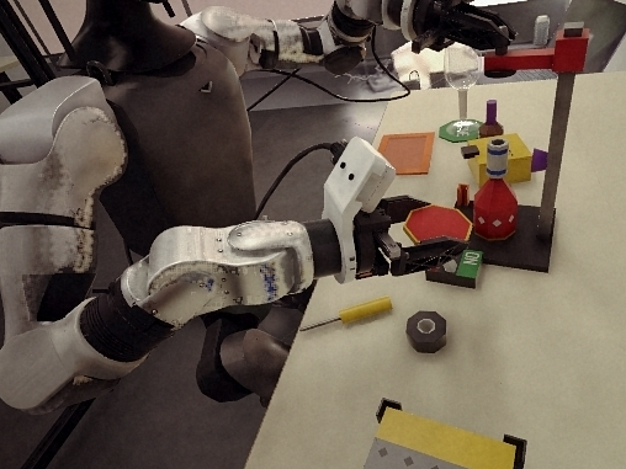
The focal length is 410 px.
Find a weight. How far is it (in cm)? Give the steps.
Pixel: (436, 339)
Opposite edges: (405, 331), (447, 331)
Apparent span = 447 − 405 = 42 px
Real span ≈ 4.5 cm
Distance from the camera = focal length × real span / apparent span = 410 × 4.5 / 42 = 43.9 cm
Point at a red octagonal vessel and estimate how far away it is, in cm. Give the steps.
Pixel: (495, 225)
Opposite edges: (495, 178), (495, 240)
Apparent span = 240 − 178 = 62 px
Real span ≈ 8.5 cm
Distance from the camera = focal length × real span / apparent span = 410 × 8.5 / 62 = 56.2 cm
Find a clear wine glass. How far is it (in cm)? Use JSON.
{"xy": [456, 70], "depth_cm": 73.9}
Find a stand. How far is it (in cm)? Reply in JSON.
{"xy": [528, 238], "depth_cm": 55.5}
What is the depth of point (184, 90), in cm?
43.6
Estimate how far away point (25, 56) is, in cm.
103.0
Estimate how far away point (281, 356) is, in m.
0.65
